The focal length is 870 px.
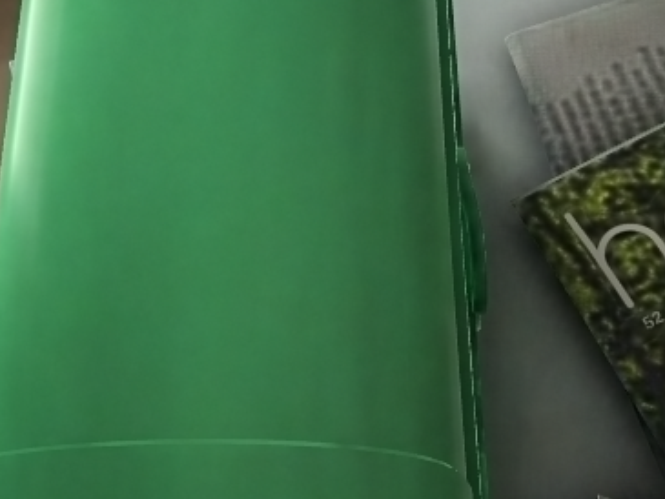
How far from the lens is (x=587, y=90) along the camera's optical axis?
213 millimetres

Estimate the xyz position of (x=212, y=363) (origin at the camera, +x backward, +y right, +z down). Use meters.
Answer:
(-0.113, -0.016, 0.015)

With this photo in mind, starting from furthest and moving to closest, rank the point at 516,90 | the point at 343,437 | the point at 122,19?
1. the point at 516,90
2. the point at 122,19
3. the point at 343,437

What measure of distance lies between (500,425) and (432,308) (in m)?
0.089

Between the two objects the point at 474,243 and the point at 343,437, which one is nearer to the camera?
the point at 343,437

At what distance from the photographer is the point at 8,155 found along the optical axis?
134mm

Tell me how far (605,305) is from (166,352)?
0.112 metres

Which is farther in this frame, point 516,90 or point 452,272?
point 516,90

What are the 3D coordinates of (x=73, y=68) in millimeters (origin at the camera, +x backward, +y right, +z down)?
(-131, -39, -28)

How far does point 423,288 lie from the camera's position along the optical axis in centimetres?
12.1

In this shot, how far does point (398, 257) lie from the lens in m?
0.120

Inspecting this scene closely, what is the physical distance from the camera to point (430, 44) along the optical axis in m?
0.140

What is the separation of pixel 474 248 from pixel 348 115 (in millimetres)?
35

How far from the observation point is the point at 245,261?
0.116 metres

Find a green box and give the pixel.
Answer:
(248, 35)

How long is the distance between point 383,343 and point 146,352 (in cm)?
3.1

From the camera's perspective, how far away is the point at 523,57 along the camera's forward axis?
21.7 centimetres

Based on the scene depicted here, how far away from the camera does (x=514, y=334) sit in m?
0.206
